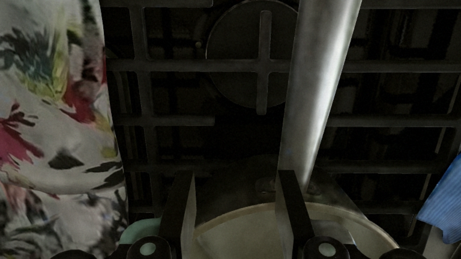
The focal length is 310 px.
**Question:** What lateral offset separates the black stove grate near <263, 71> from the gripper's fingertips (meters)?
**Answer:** Right by 0.026 meters

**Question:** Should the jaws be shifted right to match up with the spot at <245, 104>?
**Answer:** Yes

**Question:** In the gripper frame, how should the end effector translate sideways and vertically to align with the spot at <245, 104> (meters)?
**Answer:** Right by 0.013 meters, down by 0.032 meters

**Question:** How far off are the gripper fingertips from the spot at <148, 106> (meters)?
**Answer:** 0.170 meters

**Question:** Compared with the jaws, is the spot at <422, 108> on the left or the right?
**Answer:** Right

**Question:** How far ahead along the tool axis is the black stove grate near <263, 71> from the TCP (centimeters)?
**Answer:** 15.1 centimeters

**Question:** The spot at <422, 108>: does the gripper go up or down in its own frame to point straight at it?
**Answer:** Down

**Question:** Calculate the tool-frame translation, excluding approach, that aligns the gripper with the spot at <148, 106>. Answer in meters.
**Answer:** Left by 0.075 meters, down by 0.020 meters

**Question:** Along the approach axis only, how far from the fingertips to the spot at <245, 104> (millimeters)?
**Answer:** 186 millimeters

